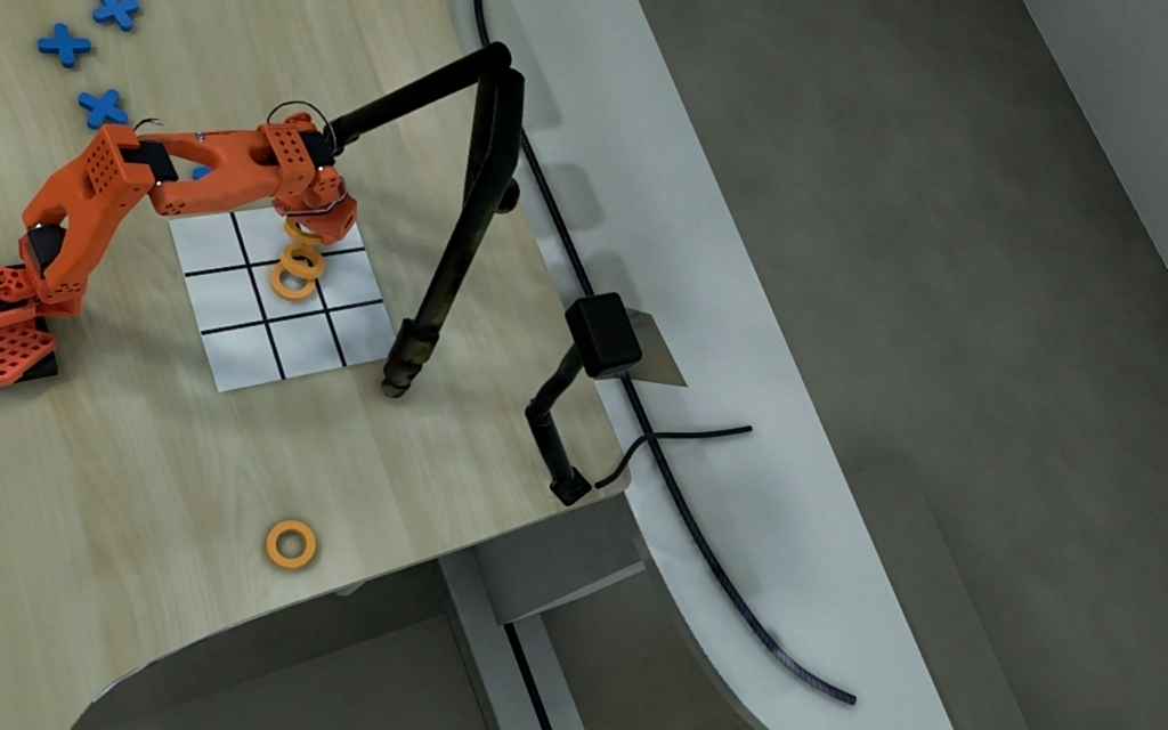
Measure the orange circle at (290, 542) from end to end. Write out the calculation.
True size ≈ 4.3 cm
Opposite edges: (290, 520), (290, 569)
Apparent size = 569 − 520 = 49 px
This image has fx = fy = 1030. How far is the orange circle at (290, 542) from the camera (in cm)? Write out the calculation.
Distance from the camera = focal length × true size / apparent size = 1030 × 4.3 / 49 = 90.4 cm
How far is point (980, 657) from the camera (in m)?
2.17
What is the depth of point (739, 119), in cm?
248.3
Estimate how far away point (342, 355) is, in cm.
100.8
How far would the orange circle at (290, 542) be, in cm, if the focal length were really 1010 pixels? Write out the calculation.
Distance from the camera = focal length × true size / apparent size = 1010 × 4.3 / 49 = 88.6 cm
